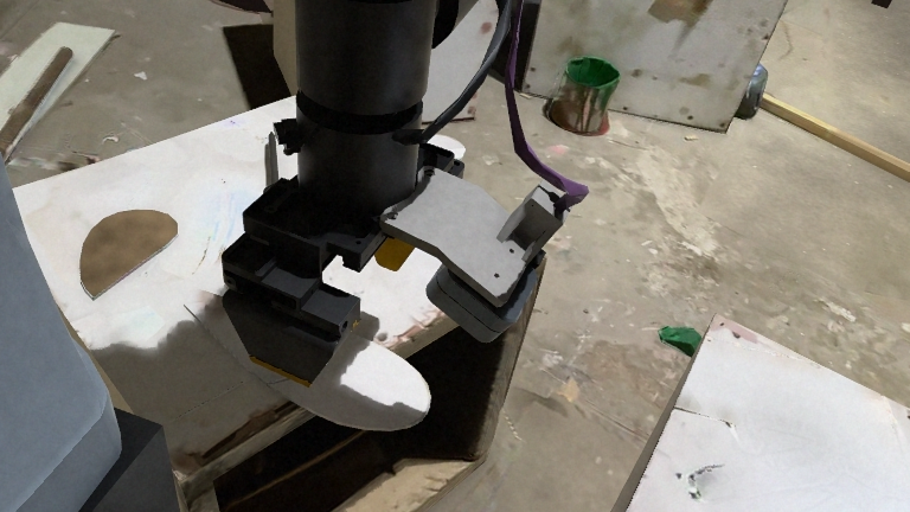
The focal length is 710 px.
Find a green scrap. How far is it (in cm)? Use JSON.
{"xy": [687, 343], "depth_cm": 92.0}
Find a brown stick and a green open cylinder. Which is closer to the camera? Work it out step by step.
Brown stick: pixel (29, 110), depth ≈ 109.8 cm
Green open cylinder: pixel (582, 90), depth ≈ 125.1 cm
Compare the depths: 109.8 < 125.1
Closer: brown stick
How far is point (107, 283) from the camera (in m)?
0.484
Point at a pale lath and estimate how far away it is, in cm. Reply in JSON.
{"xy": [806, 123], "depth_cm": 140.1}
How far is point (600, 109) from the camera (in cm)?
127.5
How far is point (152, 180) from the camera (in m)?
0.575
